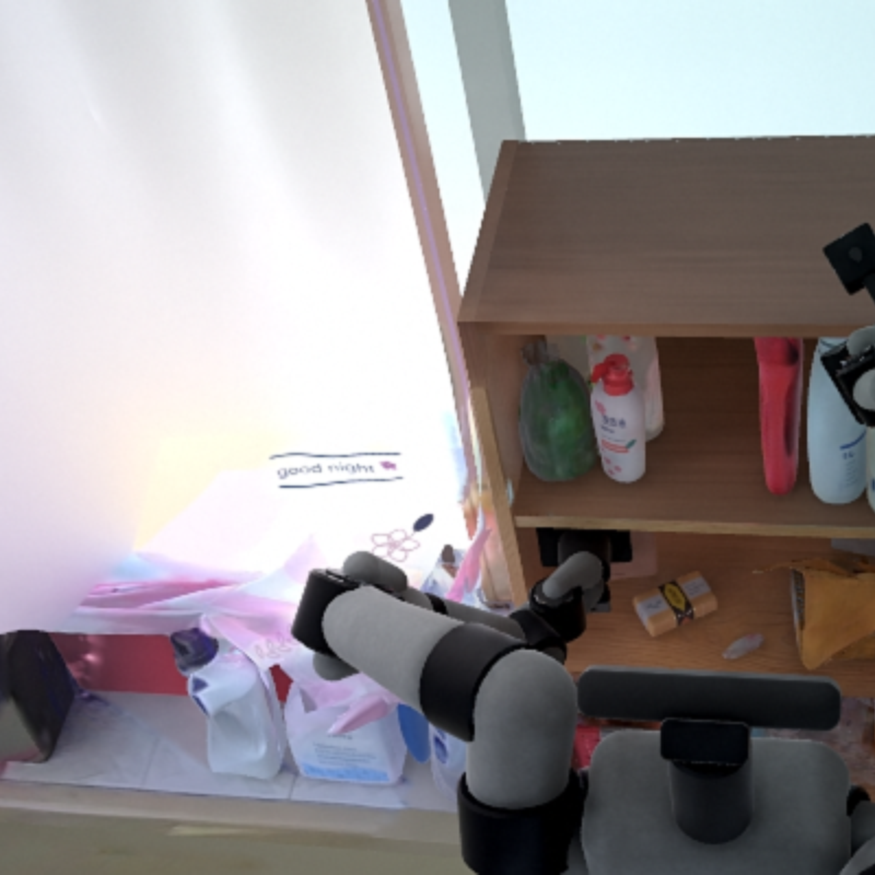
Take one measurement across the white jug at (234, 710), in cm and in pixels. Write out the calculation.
Real size: about 9.5 cm
Endpoints: (208, 718), (277, 698)
Size in the image = sqrt((277 - 208)^2 + (718 - 698)^2) = 72 px
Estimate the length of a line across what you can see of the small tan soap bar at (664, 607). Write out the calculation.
Real size: about 9.1 cm
Endpoints: (641, 618), (708, 588)
Size in the image = sqrt((708 - 641)^2 + (618 - 588)^2) = 73 px
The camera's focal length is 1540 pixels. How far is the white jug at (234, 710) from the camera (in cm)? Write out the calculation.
Depth = focal length * real size / size in the image = 1540 * 9.5 / 72 = 203.2 cm
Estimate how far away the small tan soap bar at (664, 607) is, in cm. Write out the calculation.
Depth = focal length * real size / size in the image = 1540 * 9.1 / 73 = 192.0 cm
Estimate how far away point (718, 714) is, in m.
1.04
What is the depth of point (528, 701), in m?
1.12
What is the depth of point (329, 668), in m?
1.35
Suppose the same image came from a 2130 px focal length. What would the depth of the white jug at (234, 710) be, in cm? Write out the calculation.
Depth = focal length * real size / size in the image = 2130 * 9.5 / 72 = 281.0 cm
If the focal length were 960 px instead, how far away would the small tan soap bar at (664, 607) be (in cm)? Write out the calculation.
Depth = focal length * real size / size in the image = 960 * 9.1 / 73 = 119.7 cm
